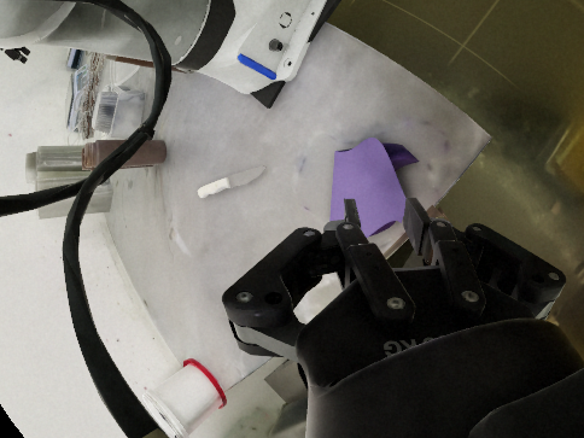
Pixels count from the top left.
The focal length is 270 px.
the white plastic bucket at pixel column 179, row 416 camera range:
20.8 inches
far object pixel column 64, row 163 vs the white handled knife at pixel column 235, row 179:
pixel column 64, row 163
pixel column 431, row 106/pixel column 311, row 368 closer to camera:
pixel column 311, row 368
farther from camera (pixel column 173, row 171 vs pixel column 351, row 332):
pixel column 173, row 171
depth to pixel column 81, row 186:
3.0 inches
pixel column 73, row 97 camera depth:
39.9 inches
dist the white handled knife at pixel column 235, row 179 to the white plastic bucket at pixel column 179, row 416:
24.7 inches
